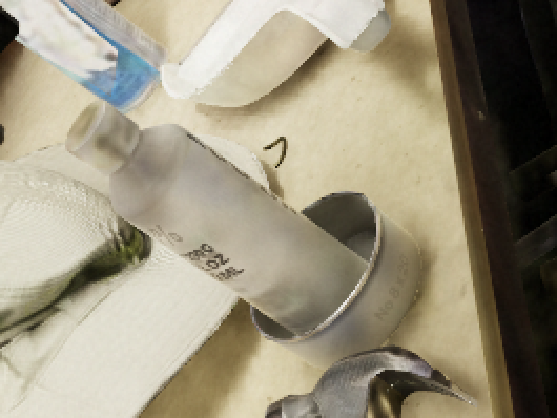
Input: What's the distance between the spot at pixel (x=459, y=339) and the spot at pixel (x=276, y=99)? [centimeters]
Output: Around 29 cm.
Input: What is the distance between the camera and the grey bottle near (x=225, y=242)? [centimeters]
Output: Around 53 cm.
Input: Does the spot at pixel (x=276, y=99) lie farther from the camera than the spot at pixel (x=459, y=339)? (Y/N)
Output: Y.
Input: Less than 90 cm between the lens and the spot at pixel (x=457, y=200)? (Y/N)
Output: Y.
Input: From the camera, how far is the spot at pixel (x=257, y=253)? [centimeters]
Output: Around 54 cm.
